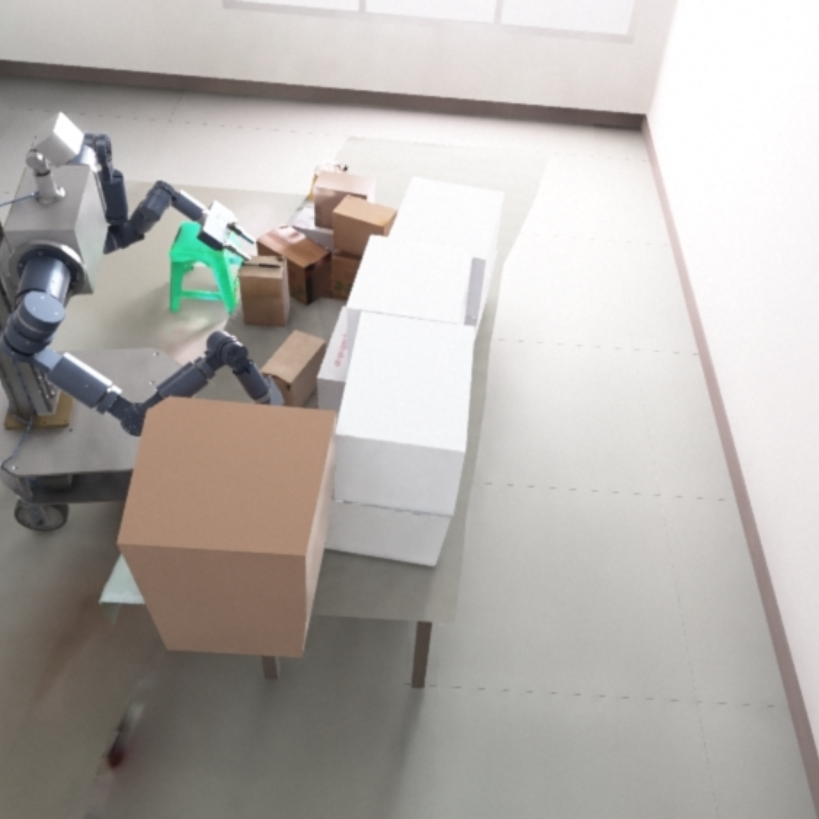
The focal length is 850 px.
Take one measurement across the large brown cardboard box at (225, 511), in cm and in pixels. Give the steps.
Actual span ≈ 60.8 cm
Opposite edges: (213, 651), (235, 401)
Apparent span = √((235 − 213)² + (651 − 401)²) = 251 px
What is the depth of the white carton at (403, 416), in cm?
223.0
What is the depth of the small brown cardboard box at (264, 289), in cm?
285.8
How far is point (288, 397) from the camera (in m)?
2.559
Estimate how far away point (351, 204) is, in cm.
285.2
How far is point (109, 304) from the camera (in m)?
3.654
